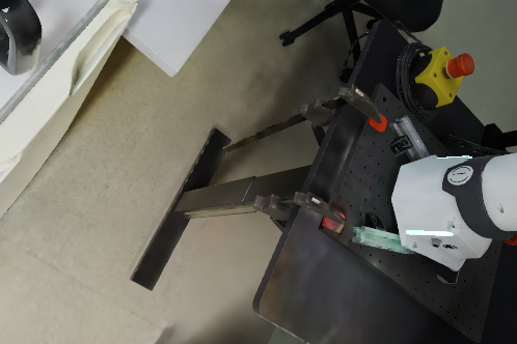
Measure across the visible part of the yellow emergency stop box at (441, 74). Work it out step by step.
Actual span ≈ 10.6 cm
Endpoints: (433, 49), (451, 102)
Apparent span = √((451 − 433)² + (102 − 49)²) = 56 px
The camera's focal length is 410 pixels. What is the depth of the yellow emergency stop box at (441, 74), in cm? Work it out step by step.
Distance = focal length × actual span / apparent span = 410 × 10.6 / 56 = 77.6 cm
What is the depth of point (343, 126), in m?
0.713
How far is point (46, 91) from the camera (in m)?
0.534
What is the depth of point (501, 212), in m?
0.569
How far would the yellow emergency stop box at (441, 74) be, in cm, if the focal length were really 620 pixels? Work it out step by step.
Distance = focal length × actual span / apparent span = 620 × 10.6 / 56 = 117.4 cm
